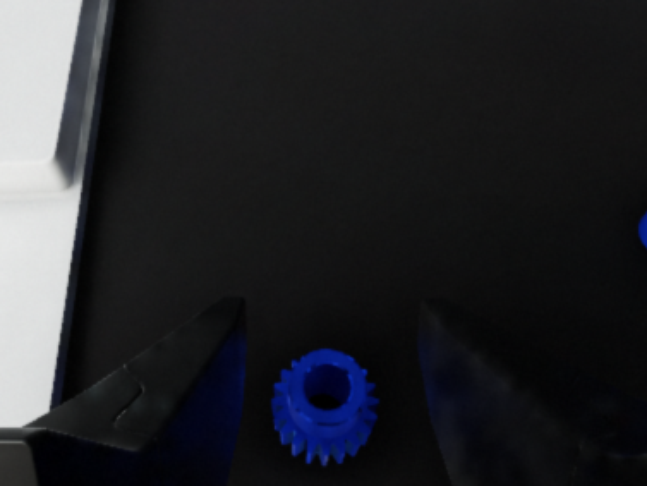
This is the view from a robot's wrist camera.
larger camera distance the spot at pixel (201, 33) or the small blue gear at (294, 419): the spot at pixel (201, 33)
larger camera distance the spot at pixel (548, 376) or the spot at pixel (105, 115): the spot at pixel (105, 115)
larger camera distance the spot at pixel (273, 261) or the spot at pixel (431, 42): the spot at pixel (431, 42)
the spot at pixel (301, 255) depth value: 0.158 m
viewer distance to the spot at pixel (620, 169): 0.175 m
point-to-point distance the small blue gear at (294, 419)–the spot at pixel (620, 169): 0.114 m
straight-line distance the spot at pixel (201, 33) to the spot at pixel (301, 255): 0.087 m
